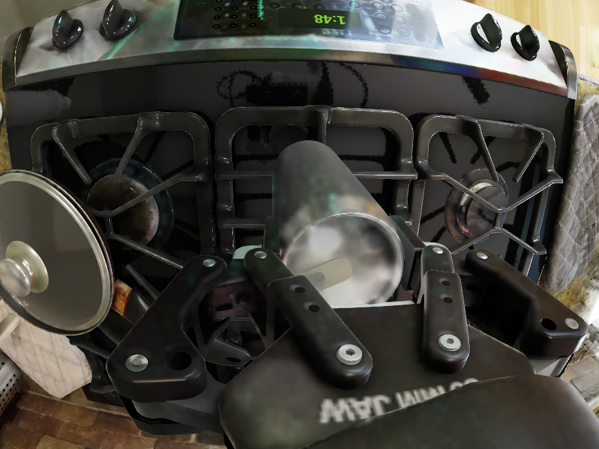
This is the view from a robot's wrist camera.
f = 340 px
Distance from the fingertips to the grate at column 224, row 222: 18 cm.
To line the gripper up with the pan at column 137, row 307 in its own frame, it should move 16 cm left and 13 cm down.
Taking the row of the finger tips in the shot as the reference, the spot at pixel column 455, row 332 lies below it.
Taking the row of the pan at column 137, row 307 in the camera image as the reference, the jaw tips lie above it.
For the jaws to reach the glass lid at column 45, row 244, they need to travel 24 cm left, 6 cm down and 9 cm forward.
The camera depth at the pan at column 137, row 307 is 31 cm.
